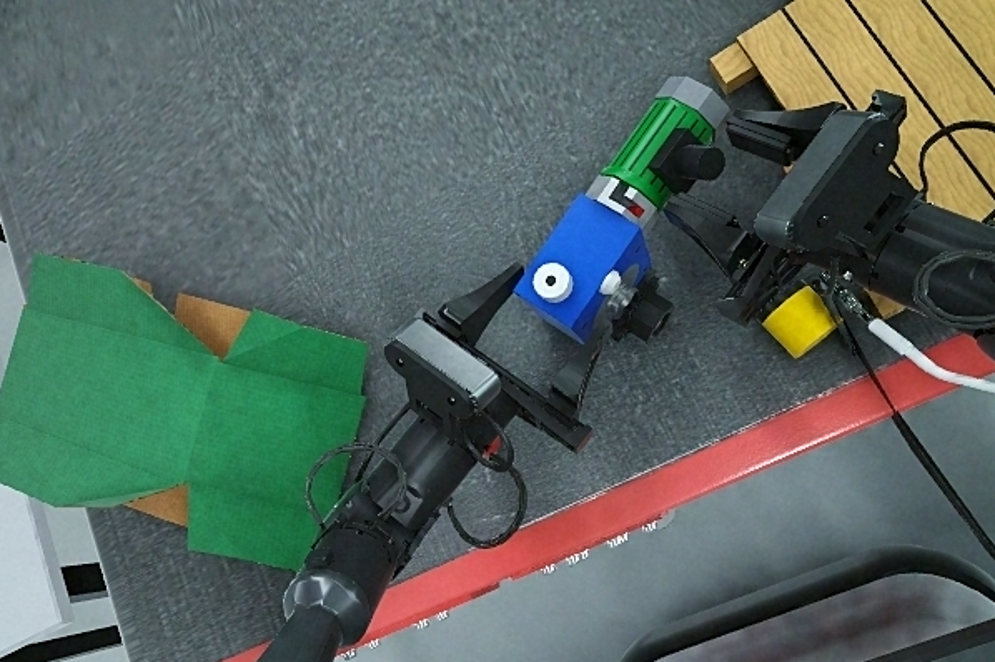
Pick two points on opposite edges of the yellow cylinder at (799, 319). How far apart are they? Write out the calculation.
Real size: about 4.5 cm
Opposite edges: (777, 297), (821, 340)
Size in the image = sqrt((821 - 777)^2 + (340 - 297)^2) = 62 px
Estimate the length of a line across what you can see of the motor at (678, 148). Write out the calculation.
Real size: about 10.1 cm
Opposite edges: (632, 213), (717, 94)
Size in the image = sqrt((717 - 632)^2 + (213 - 94)^2) = 146 px
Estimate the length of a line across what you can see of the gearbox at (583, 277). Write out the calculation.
Real size: about 11.4 cm
Opposite edges: (552, 324), (640, 194)
Size in the image = sqrt((640 - 552)^2 + (324 - 194)^2) = 157 px
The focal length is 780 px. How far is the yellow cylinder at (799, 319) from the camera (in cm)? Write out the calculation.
Distance = focal length * real size / size in the image = 780 * 4.5 / 62 = 56.6 cm
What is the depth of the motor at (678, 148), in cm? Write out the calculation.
Distance = focal length * real size / size in the image = 780 * 10.1 / 146 = 54.0 cm
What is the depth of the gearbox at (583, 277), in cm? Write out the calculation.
Distance = focal length * real size / size in the image = 780 * 11.4 / 157 = 56.6 cm
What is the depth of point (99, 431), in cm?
73.2
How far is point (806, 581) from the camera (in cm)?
114.4
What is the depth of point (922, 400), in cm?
58.2
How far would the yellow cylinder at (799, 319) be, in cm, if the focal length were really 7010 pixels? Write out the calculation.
Distance = focal length * real size / size in the image = 7010 * 4.5 / 62 = 508.8 cm
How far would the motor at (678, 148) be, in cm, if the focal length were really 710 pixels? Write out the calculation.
Distance = focal length * real size / size in the image = 710 * 10.1 / 146 = 49.1 cm
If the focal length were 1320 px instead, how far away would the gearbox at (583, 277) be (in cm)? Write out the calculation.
Distance = focal length * real size / size in the image = 1320 * 11.4 / 157 = 95.8 cm
